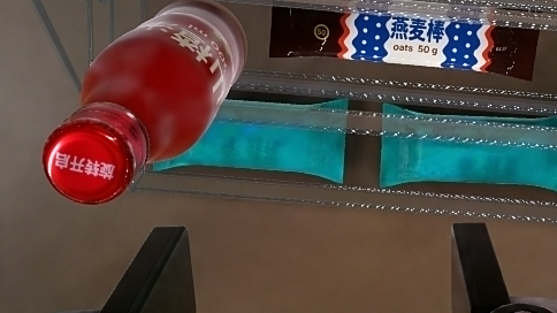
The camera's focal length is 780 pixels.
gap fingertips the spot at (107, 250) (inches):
16.1
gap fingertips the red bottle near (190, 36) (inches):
7.2
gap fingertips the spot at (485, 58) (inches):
9.9
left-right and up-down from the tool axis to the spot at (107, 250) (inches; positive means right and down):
(-6.6, 6.2)
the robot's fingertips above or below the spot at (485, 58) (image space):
below
